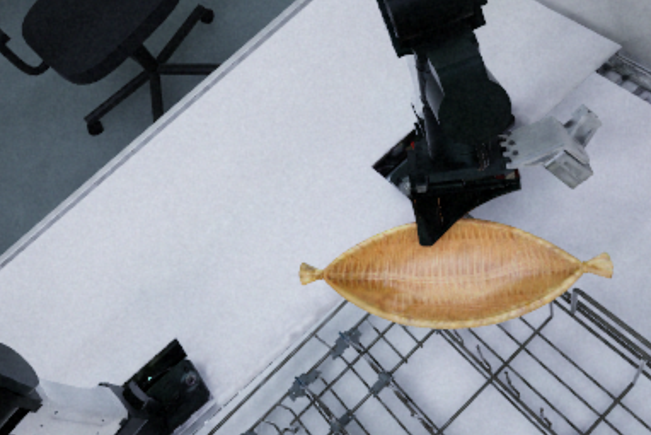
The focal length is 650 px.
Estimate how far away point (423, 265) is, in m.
0.679
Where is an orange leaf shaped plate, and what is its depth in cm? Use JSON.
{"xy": [464, 266], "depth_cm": 66.7}
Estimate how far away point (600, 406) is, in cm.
77.1
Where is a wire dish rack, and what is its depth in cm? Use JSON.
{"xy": [387, 377], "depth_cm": 82.6}
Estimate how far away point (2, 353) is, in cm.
64.2
